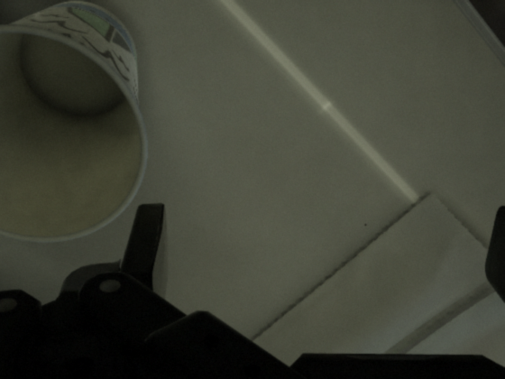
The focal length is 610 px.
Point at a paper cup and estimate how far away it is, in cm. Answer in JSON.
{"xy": [73, 153], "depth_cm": 30.5}
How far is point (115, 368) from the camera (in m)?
0.118
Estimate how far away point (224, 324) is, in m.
0.099
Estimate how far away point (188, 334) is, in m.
0.096
